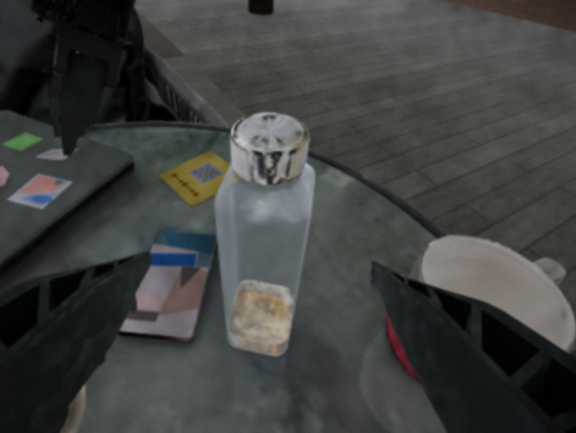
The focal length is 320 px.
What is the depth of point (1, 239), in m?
0.30
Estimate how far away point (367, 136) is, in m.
1.90
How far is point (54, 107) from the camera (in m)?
0.30
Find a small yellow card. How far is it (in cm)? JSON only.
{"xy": [202, 177], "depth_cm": 41.6}
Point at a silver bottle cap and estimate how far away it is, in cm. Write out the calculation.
Location: (283, 147)
Opposite edges: (231, 144), (307, 153)
Size in the image = sqrt((307 - 231)^2 + (153 - 144)^2) = 77 px
Real size ≈ 3.5 cm
Distance from the camera = focal length * real size / size in the image = 320 * 3.5 / 77 = 14.5 cm
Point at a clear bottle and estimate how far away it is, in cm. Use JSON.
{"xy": [279, 234], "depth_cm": 15.8}
